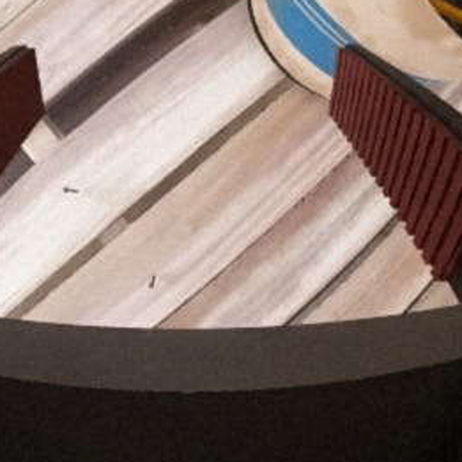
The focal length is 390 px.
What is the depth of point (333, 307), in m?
0.289
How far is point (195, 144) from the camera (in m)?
0.276
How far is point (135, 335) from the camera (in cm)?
2.6
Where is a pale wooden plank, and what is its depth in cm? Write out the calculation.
Position in the image: (138, 262)
Opposite edges: (163, 195), (224, 267)
Span in the image = √((224 − 163)² + (267 − 195)²) = 94 px
Real span ≈ 6.9 cm
Depth = focal length × real span / span in the image = 390 × 6.9 / 94 = 28.6 cm
